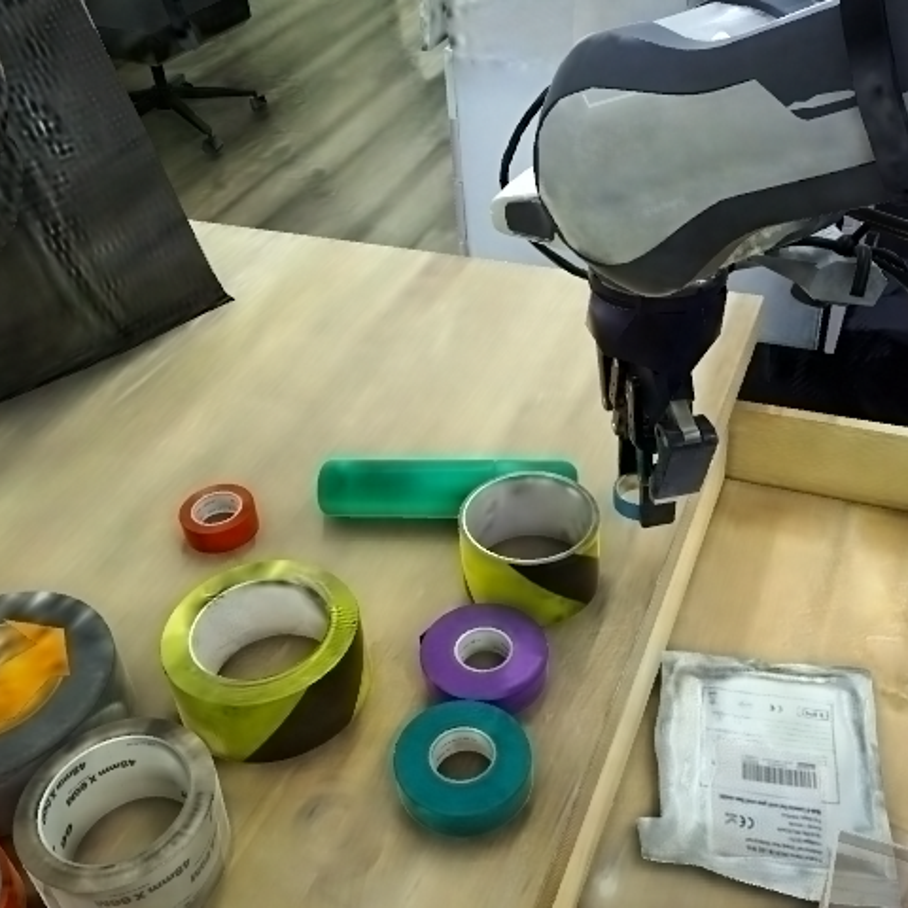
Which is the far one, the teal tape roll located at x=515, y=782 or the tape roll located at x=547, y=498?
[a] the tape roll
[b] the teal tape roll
[a]
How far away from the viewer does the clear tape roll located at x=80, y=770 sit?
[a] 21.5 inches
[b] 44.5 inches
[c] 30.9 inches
[a]
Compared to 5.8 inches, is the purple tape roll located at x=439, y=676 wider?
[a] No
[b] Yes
[a]
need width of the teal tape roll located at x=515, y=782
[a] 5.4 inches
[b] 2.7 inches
[b]
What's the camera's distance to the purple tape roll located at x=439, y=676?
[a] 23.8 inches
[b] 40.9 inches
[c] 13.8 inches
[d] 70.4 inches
[a]
